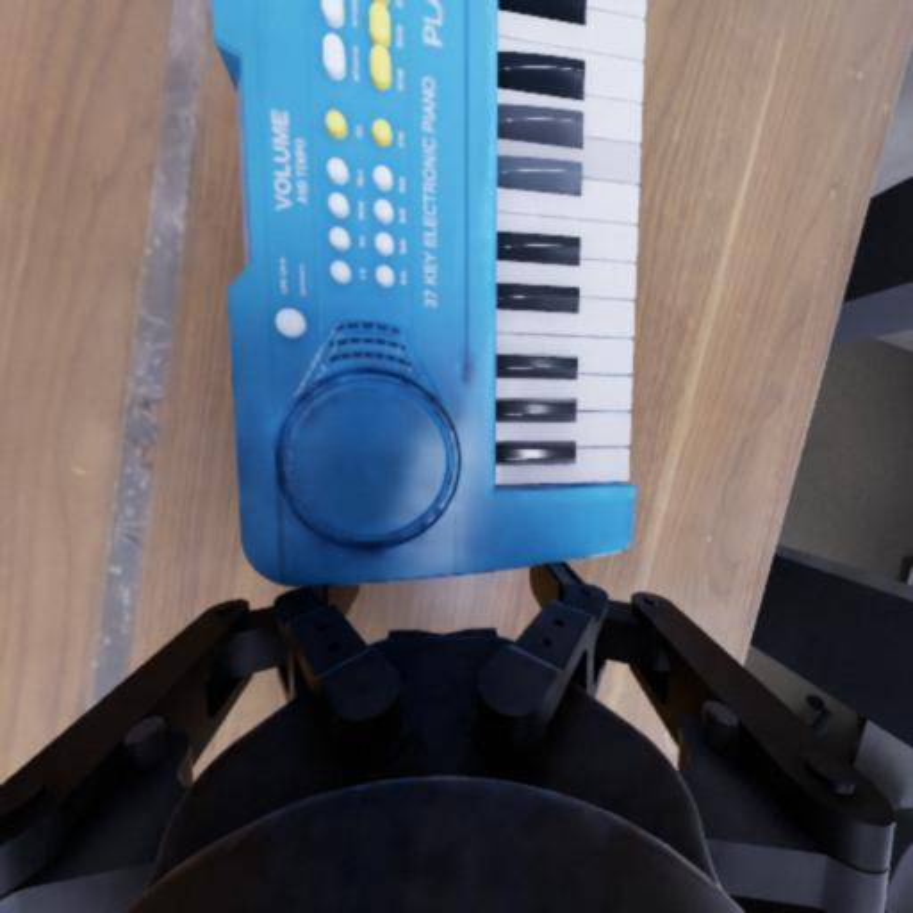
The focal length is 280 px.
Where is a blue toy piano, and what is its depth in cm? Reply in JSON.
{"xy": [423, 407], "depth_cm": 10.8}
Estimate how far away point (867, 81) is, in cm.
21.2
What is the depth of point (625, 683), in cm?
22.7
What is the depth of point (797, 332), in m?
0.221
